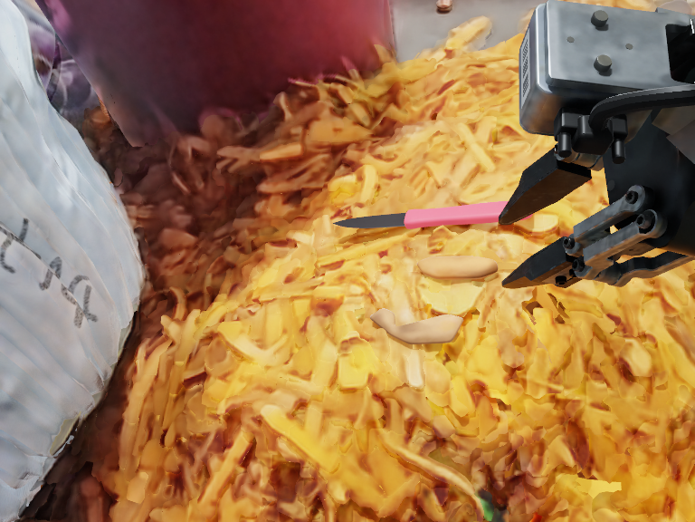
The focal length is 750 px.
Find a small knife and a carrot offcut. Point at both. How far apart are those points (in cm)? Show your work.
Small knife: pixel (480, 213), depth: about 55.6 cm
Carrot offcut: pixel (409, 334), depth: about 50.3 cm
Gap across the image: about 10.2 cm
Depth gap = 55.6 - 50.3 = 5.3 cm
Total distance = sqrt(gap across the image^2 + depth gap^2) = sqrt(10.2^2 + 5.3^2) = 11.5 cm
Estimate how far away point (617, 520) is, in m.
0.550
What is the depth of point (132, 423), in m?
0.701
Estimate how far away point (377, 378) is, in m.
0.499
